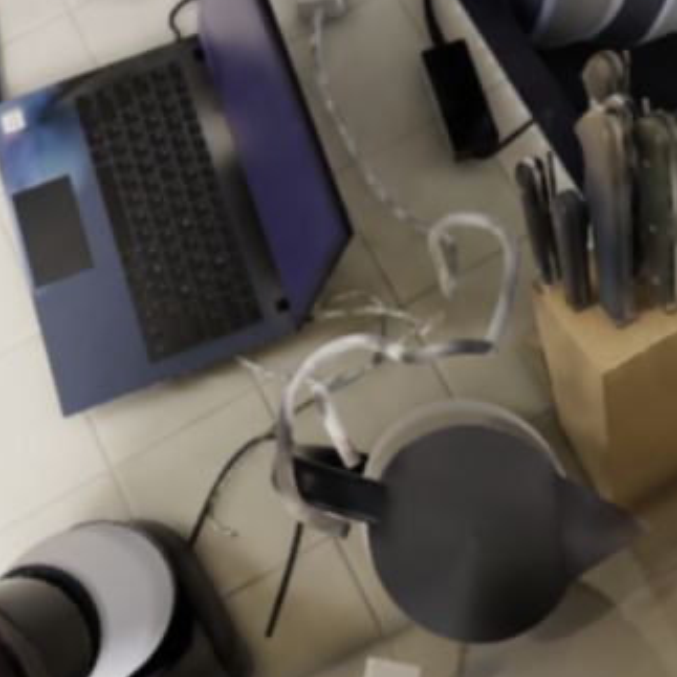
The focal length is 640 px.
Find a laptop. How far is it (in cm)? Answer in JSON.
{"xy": [170, 248], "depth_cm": 59.9}
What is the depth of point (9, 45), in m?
0.675
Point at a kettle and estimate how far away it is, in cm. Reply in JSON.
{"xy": [508, 539], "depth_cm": 35.1}
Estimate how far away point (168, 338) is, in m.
0.583
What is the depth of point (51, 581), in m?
0.439
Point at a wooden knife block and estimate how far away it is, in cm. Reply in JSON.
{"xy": [581, 367], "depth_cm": 42.0}
